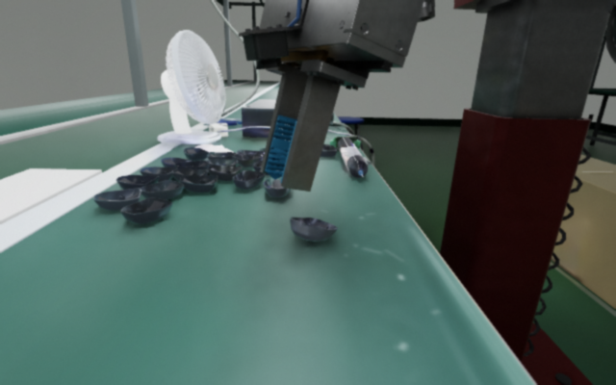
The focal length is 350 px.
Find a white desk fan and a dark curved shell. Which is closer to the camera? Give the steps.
White desk fan: at (204, 81), depth ≈ 66.1 cm
Dark curved shell: at (116, 196), depth ≈ 38.2 cm
Compare the depths: 38.2 < 66.1
Closer: dark curved shell
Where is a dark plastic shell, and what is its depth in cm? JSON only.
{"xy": [313, 230], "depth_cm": 28.9}
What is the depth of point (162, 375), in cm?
17.3
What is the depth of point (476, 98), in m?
0.591
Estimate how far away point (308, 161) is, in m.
0.253
